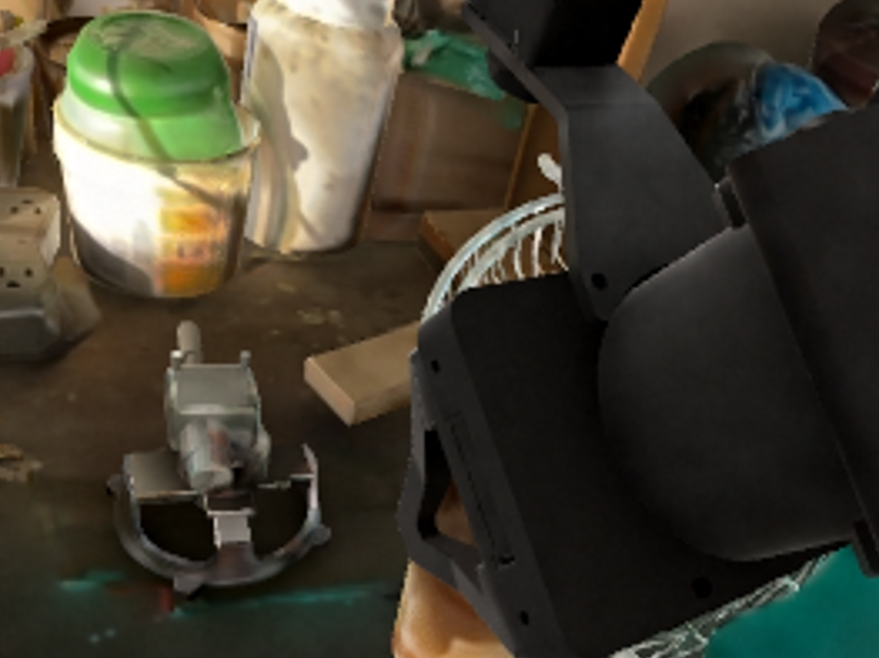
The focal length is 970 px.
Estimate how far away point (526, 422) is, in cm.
16.1
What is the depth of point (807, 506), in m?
0.147
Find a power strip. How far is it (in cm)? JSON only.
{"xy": [1, 242], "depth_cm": 50.1}
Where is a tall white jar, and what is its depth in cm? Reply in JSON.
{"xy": [302, 81], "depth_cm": 55.1}
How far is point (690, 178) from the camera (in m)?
0.194
